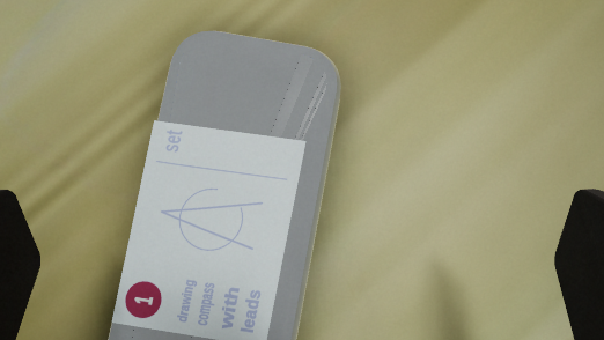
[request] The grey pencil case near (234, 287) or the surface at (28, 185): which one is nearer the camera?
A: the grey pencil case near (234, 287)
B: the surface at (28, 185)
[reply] A
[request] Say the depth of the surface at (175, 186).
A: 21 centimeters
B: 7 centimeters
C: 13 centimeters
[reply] C
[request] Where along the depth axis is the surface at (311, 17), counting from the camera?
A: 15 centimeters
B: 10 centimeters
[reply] A
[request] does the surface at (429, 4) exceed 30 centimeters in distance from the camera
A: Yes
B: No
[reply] B
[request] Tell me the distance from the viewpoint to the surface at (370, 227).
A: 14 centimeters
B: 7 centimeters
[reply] A
